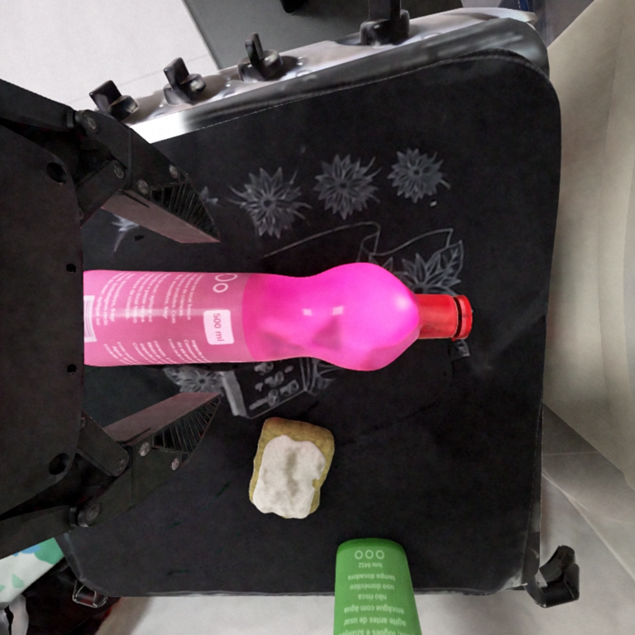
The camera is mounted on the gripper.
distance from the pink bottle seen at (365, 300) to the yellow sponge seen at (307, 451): 5.8 inches
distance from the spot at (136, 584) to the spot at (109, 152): 19.0 inches
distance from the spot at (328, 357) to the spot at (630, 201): 12.6 inches
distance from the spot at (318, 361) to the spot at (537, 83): 9.1 inches
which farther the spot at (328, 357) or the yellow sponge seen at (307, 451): the yellow sponge seen at (307, 451)
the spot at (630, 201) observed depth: 9.9 inches
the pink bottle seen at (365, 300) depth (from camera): 5.9 inches
